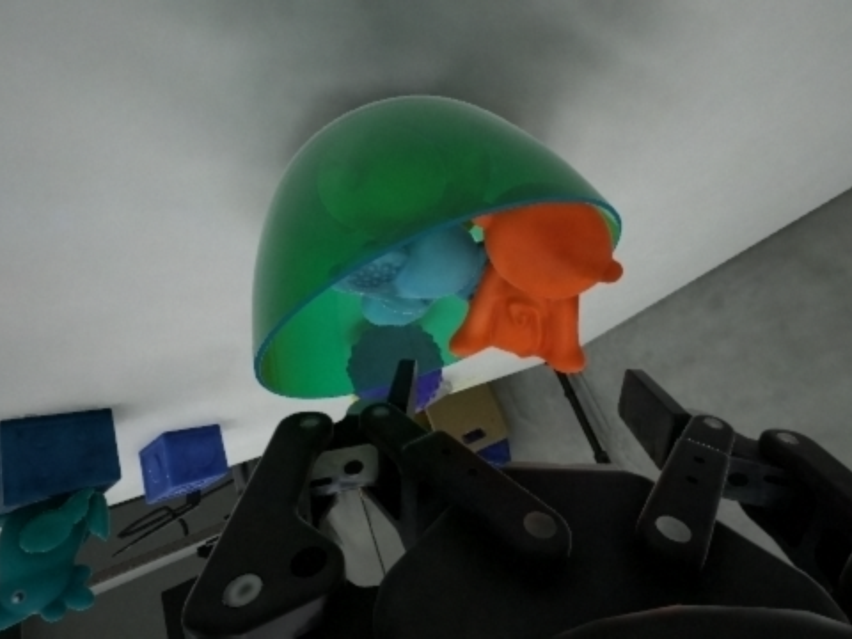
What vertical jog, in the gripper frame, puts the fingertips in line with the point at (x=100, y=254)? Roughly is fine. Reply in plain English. The gripper should go 5 centimeters up.
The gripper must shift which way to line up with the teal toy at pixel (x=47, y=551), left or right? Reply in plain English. It's left for the teal toy at pixel (x=47, y=551).
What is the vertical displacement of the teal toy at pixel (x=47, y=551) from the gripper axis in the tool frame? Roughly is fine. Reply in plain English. Move 13 centimeters down.
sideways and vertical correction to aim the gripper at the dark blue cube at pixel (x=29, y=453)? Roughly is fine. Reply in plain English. It needs 29 centimeters left and 8 centimeters down.
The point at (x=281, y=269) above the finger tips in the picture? Yes.
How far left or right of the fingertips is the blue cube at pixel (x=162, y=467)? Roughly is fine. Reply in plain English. 31 centimeters left.
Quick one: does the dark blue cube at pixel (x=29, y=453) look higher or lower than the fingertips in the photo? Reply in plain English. The dark blue cube at pixel (x=29, y=453) is lower in the photo.
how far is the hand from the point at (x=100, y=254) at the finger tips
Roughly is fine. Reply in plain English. It's 18 centimeters.
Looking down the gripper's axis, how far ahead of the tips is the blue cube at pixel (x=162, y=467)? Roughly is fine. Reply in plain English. Roughly 16 centimeters.
